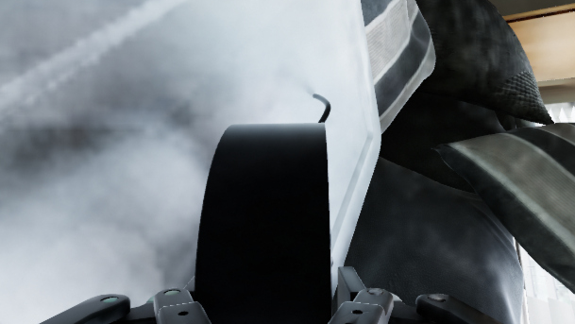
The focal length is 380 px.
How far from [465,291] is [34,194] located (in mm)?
467

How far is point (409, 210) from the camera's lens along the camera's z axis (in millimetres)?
606

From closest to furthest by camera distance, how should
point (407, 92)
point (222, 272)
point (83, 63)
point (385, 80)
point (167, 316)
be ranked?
point (167, 316)
point (222, 272)
point (83, 63)
point (385, 80)
point (407, 92)

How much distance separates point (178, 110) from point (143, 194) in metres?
0.053

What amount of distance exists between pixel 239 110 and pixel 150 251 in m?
0.118

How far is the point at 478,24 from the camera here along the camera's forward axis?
962 mm

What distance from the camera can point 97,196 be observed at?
6.95 inches

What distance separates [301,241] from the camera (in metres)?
0.133

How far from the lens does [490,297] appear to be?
0.475 meters

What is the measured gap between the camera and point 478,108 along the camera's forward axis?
3.596 feet

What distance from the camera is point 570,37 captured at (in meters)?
1.596

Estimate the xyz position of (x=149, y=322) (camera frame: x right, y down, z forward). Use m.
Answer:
(-0.044, 0.051, 0.119)

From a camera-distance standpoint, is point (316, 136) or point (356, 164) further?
point (356, 164)

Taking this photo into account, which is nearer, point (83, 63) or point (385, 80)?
point (83, 63)

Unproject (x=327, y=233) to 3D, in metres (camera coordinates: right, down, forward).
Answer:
(0.014, 0.025, 0.134)

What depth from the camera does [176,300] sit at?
0.390ft

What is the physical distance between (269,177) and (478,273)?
467 millimetres

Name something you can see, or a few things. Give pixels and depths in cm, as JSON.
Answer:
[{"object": "black cables", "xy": [324, 117], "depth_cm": 31.3}]
